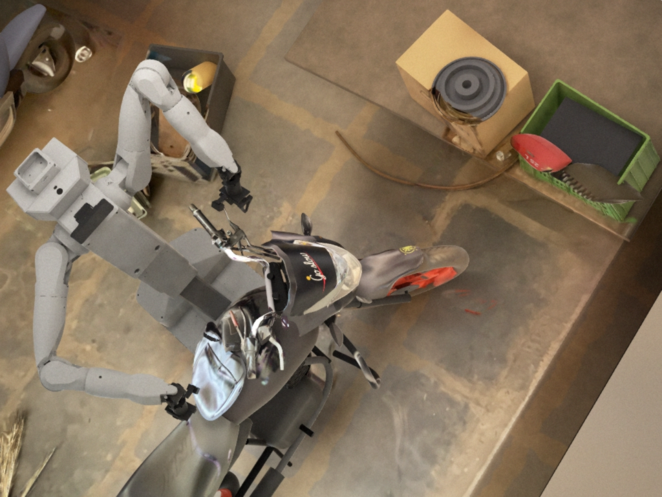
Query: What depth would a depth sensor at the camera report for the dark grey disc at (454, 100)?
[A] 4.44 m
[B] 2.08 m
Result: [A] 4.44 m
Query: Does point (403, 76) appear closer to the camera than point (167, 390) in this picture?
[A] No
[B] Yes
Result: [A] No
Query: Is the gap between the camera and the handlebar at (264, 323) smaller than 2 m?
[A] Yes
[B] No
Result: [B] No
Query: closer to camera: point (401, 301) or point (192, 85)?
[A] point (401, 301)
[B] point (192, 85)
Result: [A] point (401, 301)
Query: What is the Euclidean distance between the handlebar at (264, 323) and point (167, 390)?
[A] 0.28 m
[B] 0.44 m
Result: [B] 0.44 m
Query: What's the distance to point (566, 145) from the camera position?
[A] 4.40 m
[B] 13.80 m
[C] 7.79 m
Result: [A] 4.40 m
